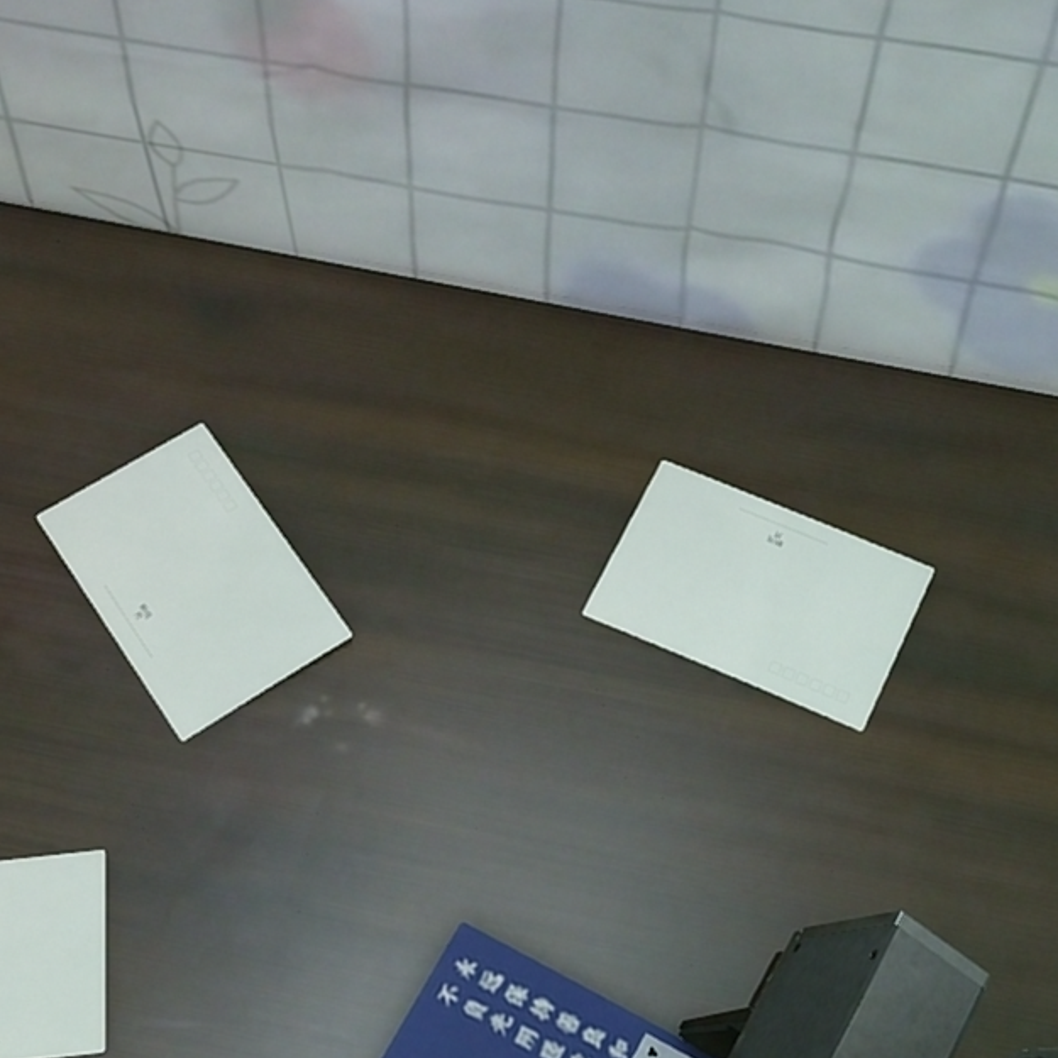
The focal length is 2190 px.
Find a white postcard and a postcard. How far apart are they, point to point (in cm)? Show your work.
White postcard: pixel (219, 591), depth ≈ 103.9 cm
Postcard: pixel (683, 576), depth ≈ 104.2 cm
Difference in the image plane ≈ 22.0 cm
Depth difference = 104.2 − 103.9 = 0.3 cm
Distance = √(difference in the image plane² + depth difference²) = √(22.0² + 0.3²) = 22.0 cm
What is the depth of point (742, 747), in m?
1.005
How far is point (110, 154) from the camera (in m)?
1.098
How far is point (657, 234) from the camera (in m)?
1.063
